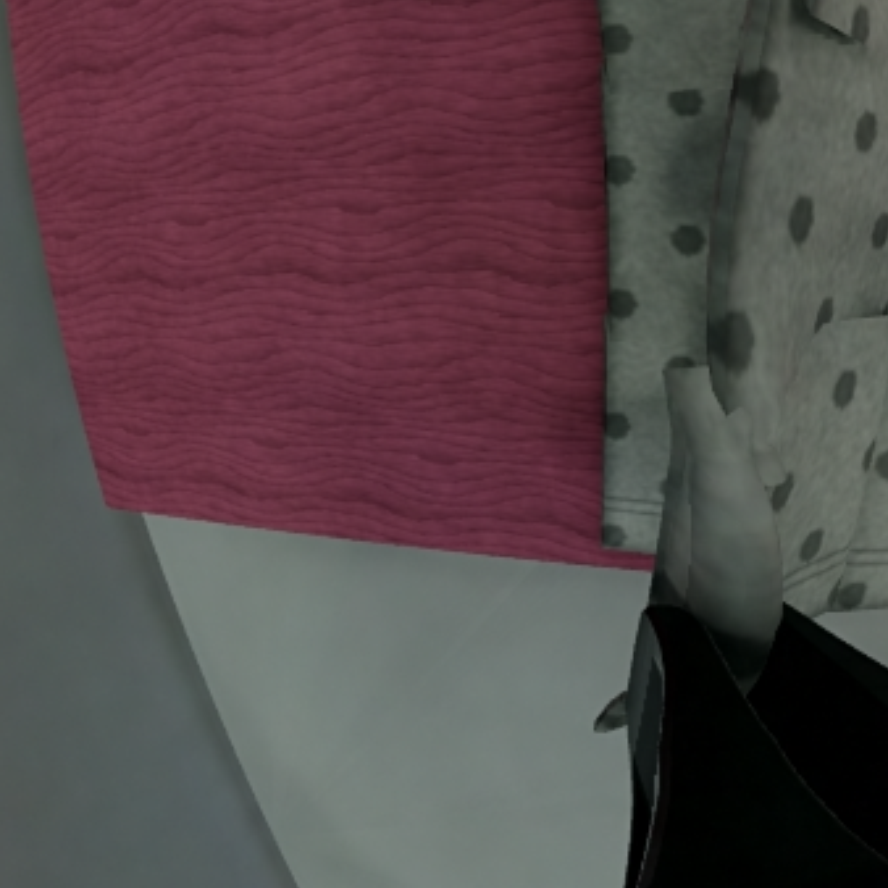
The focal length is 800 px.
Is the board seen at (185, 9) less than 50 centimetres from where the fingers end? yes
